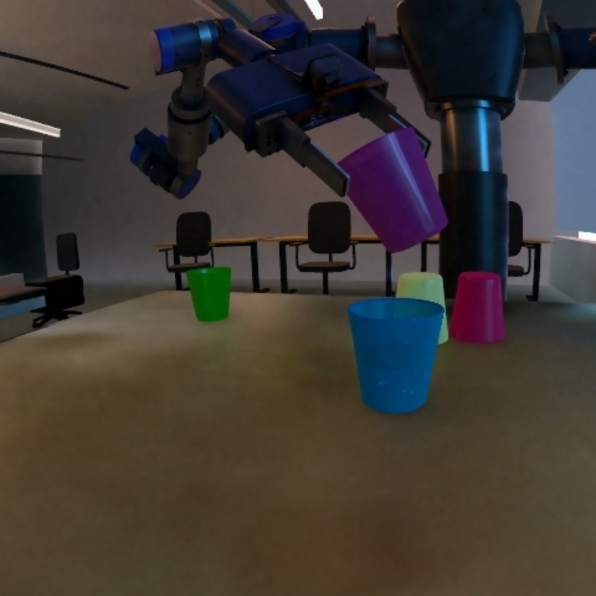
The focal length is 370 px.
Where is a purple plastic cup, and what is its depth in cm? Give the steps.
Position in the image: (406, 219)
Edges: (372, 141), (413, 247)
Span in pixels = sqrt((413 - 372)**2 + (247 - 141)**2) = 114 px
Real span ~ 8.5 cm
Distance from the camera = focal length * real span / span in pixels = 370 * 8.5 / 114 = 27.6 cm
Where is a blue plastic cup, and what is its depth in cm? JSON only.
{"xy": [395, 325], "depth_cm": 26.5}
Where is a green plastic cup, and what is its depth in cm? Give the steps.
Position in the image: (211, 279)
Edges: (191, 294), (229, 294)
Span in pixels = 229 - 191 = 38 px
Real span ~ 6.4 cm
Distance from the camera = focal length * real span / span in pixels = 370 * 6.4 / 38 = 62.3 cm
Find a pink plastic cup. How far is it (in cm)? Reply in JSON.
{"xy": [482, 302], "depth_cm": 44.8}
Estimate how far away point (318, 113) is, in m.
0.32
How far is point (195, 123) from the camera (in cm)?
48.6
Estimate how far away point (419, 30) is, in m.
0.64
